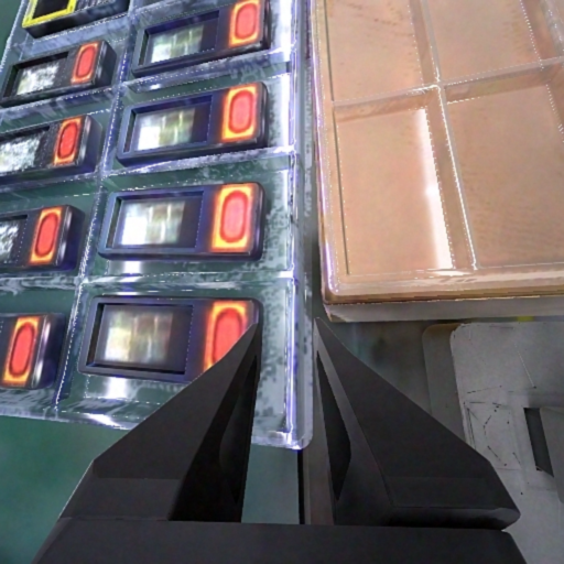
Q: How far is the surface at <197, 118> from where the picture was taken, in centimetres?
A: 18.7 centimetres.
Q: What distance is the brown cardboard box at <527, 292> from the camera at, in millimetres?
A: 166 millimetres.
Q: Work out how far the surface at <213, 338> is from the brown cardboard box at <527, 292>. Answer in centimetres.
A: 21.6 centimetres.
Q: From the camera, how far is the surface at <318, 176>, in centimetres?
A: 21.6 centimetres.
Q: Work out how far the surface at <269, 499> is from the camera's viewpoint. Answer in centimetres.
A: 13.5 centimetres.
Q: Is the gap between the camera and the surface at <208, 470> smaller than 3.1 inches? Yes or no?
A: Yes.
